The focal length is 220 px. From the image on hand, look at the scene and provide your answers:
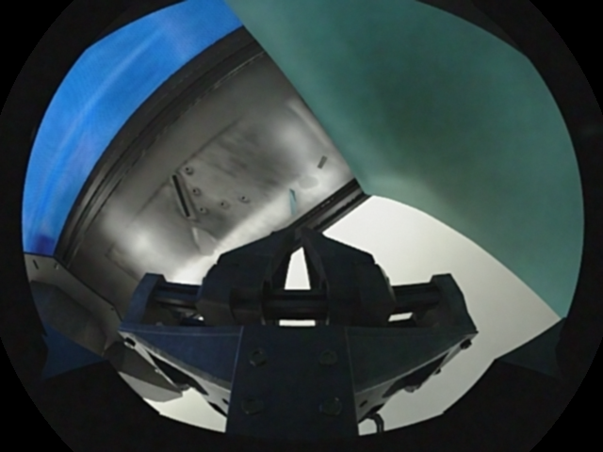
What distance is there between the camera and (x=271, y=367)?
4.3 centimetres

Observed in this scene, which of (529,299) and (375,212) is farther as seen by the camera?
(375,212)

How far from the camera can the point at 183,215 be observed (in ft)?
0.633

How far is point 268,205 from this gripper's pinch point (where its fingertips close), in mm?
64

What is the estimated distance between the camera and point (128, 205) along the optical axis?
0.552 feet

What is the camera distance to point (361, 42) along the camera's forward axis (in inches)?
3.27

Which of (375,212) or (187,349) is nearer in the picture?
(187,349)

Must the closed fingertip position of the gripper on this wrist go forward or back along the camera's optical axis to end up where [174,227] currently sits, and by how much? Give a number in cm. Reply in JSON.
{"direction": "forward", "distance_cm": 3.1}

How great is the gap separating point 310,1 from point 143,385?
0.405 m

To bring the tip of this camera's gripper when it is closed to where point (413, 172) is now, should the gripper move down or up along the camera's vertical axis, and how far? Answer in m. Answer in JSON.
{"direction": "up", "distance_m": 0.040}

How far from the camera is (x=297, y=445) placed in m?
0.027

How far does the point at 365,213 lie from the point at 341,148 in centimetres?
38.2

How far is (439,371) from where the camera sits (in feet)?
0.255

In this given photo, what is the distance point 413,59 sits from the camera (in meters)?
0.069

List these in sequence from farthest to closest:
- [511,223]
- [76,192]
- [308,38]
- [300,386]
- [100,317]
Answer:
[100,317] > [76,192] > [308,38] > [511,223] > [300,386]

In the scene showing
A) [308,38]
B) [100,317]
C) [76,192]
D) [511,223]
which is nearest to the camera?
[511,223]

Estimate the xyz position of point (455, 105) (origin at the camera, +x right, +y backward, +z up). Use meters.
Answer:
(0.066, -0.069, 0.051)

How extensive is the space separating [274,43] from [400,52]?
0.303 feet

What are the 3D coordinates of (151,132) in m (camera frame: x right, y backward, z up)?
(-0.114, -0.131, 0.071)

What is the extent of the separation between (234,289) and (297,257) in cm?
49.0

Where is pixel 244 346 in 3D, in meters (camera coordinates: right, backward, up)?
(-0.014, -0.047, -0.029)

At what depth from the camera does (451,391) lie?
0.197 metres

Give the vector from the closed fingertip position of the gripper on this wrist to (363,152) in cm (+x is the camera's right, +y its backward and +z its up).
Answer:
(5.1, 0.0, 6.2)

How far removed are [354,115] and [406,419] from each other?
0.375 metres

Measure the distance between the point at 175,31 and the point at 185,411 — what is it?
28.65 inches

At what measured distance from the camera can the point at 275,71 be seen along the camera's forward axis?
6.02 inches

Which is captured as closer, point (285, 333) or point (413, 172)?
point (285, 333)
